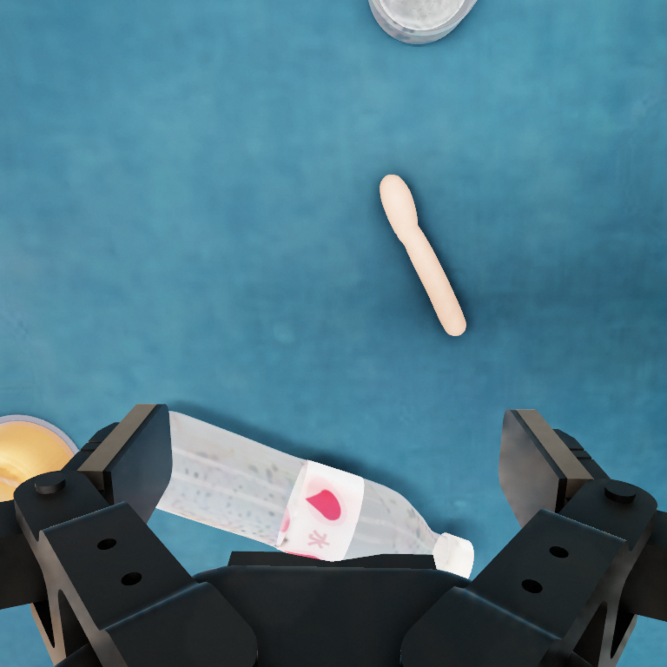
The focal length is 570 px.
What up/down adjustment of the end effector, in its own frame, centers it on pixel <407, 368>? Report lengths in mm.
down: 59
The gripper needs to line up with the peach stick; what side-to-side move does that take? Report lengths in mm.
right: 37
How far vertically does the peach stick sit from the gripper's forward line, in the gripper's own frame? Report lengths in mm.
up: 54
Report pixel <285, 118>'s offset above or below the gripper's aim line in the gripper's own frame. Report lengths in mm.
up: 99
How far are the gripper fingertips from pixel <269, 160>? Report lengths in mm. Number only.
242
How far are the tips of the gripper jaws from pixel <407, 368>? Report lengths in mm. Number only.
237
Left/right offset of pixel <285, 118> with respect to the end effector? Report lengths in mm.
left: 33
